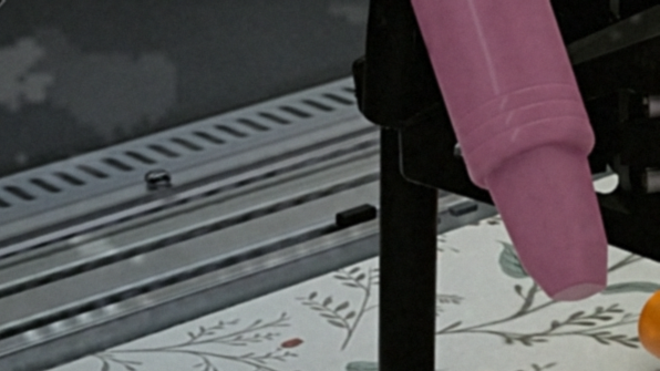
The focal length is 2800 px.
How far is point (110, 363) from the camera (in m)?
0.92
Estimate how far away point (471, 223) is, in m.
1.05
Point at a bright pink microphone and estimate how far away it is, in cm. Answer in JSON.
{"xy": [499, 68], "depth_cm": 67.9}
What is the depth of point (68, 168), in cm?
107.2
